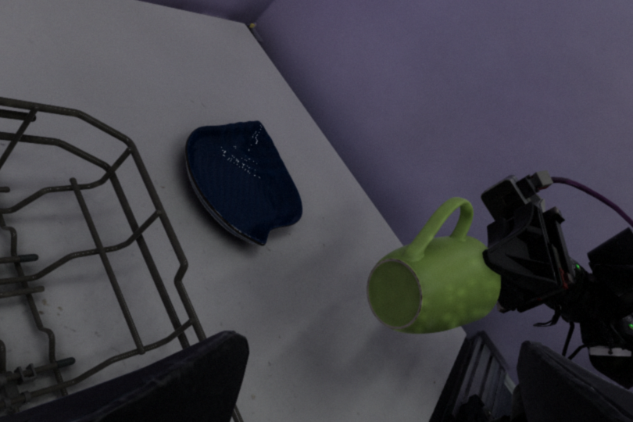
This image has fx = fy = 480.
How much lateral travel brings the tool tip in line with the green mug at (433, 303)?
Right by 33 mm
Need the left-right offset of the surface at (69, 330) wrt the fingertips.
Left by 242 mm
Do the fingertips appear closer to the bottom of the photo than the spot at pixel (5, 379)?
No
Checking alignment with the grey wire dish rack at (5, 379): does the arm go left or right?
Left
